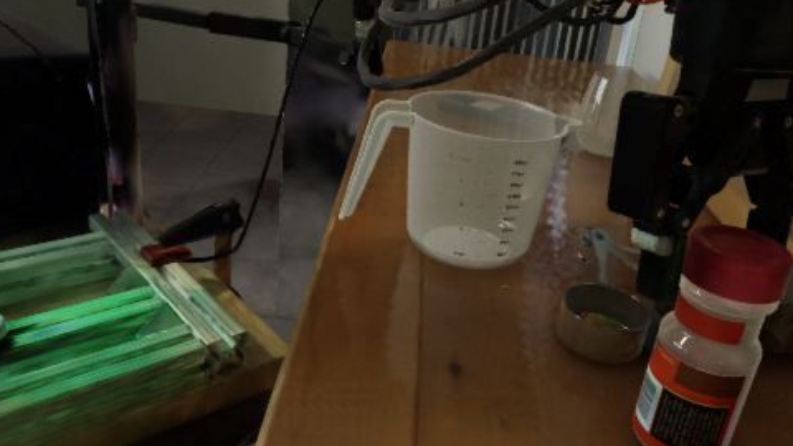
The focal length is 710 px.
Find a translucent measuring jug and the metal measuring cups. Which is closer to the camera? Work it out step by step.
Translucent measuring jug: pixel (468, 164), depth: about 53.0 cm
Metal measuring cups: pixel (595, 337), depth: about 47.5 cm
Depths: 47.5 < 53.0
Closer: metal measuring cups
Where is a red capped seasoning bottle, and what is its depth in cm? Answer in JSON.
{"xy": [684, 408], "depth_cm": 38.2}
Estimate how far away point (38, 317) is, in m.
0.573
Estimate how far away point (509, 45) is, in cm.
27.4
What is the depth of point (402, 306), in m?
0.522
